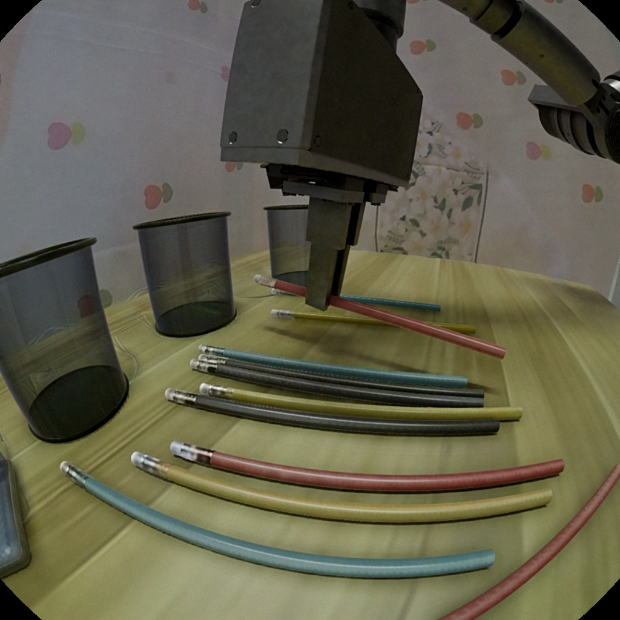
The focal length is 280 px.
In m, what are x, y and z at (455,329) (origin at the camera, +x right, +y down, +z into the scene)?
(0.124, 0.016, 0.219)

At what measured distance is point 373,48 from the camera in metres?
0.091

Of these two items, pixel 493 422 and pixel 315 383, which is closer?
pixel 493 422

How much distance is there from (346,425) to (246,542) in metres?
0.072

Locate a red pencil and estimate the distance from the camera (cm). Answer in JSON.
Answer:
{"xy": [412, 326], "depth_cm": 15.9}

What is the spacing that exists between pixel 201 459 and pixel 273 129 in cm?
13.7

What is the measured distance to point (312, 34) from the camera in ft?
0.212

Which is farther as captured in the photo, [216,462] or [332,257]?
[332,257]

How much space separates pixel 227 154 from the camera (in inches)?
4.04

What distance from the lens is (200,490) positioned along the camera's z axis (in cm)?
9.3

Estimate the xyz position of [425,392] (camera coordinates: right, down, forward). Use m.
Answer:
(0.065, 0.046, 0.145)

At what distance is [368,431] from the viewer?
0.126 m

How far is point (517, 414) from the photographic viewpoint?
0.385 ft

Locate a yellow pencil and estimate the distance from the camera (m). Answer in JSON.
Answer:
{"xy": [275, 498], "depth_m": 0.088}

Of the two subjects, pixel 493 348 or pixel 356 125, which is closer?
pixel 356 125

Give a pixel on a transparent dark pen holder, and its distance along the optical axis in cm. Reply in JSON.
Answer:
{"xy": [59, 359], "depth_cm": 9.9}

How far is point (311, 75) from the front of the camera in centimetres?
7.2

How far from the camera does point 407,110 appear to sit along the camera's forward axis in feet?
0.489

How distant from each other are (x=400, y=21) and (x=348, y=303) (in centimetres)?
18.3

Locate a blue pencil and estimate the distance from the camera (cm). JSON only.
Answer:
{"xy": [413, 564], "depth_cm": 5.9}

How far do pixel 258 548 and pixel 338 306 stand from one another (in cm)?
14.6
